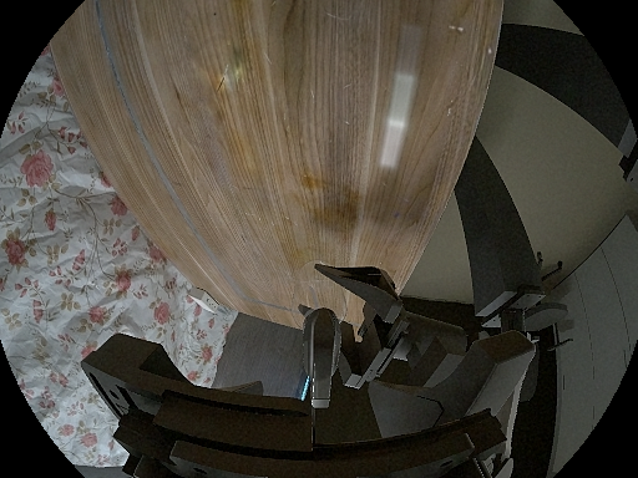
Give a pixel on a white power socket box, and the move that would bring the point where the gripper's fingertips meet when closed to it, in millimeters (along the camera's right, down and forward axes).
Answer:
(203, 299), offset (-458, 140, 685)

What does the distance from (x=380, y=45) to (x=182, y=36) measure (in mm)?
215

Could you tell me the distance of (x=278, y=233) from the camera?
1.310 ft

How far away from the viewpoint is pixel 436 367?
14.0 centimetres

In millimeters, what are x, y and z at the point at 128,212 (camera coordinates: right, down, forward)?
(-550, -78, 505)

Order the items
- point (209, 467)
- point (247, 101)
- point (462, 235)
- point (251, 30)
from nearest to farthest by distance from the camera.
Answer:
1. point (209, 467)
2. point (251, 30)
3. point (247, 101)
4. point (462, 235)

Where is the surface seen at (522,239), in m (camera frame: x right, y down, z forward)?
(0.542, 0.002, 0.445)

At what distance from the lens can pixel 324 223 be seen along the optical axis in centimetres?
34.9

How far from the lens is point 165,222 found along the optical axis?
0.485 metres

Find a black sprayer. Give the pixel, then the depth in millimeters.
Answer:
(328, 340), 154 millimeters

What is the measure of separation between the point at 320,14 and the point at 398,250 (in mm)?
334

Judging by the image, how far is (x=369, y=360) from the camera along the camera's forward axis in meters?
0.200

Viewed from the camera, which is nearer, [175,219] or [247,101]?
[247,101]

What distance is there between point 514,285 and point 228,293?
85.0cm

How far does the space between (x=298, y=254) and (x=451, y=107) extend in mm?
351

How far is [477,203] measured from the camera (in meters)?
0.562

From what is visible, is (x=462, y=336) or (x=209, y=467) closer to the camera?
(x=209, y=467)

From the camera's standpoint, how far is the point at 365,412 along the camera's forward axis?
1.530 m

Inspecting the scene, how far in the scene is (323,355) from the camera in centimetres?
15.1
